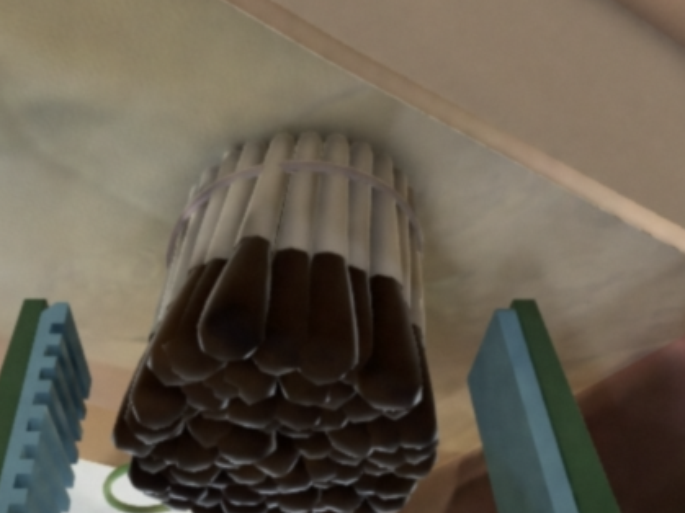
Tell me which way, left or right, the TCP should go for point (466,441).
right
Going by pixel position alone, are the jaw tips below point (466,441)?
no
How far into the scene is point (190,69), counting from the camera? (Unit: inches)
around 5.0 in
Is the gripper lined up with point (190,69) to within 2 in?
yes
